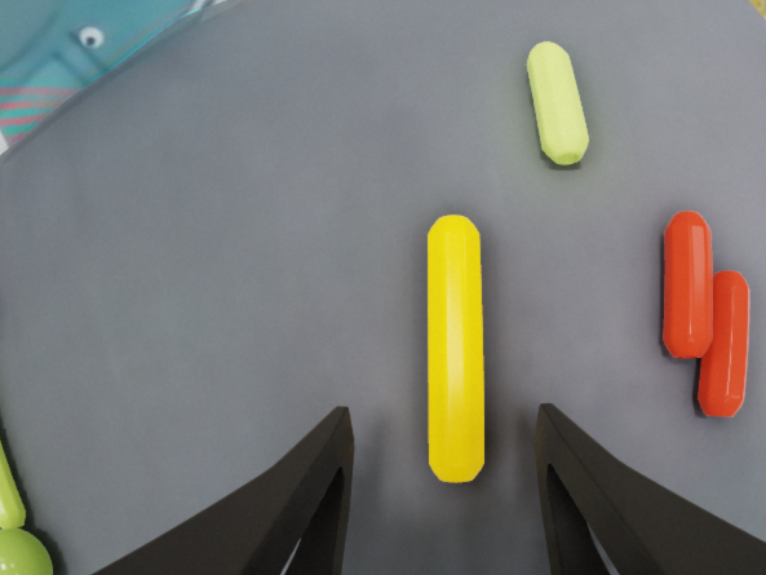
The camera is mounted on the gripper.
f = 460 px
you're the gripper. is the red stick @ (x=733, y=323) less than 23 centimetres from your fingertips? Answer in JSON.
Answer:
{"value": true}
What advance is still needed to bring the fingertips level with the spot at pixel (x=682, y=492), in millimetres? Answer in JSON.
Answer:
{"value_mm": 11}
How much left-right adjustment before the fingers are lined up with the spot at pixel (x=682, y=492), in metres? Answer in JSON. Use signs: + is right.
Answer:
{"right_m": 0.09}
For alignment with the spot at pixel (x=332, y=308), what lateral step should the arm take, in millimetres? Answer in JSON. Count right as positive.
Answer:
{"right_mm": -39}
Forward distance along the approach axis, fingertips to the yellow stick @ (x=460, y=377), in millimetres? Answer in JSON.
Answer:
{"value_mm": 30}
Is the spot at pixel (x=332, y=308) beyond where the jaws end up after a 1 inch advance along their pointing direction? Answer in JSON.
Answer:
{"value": true}
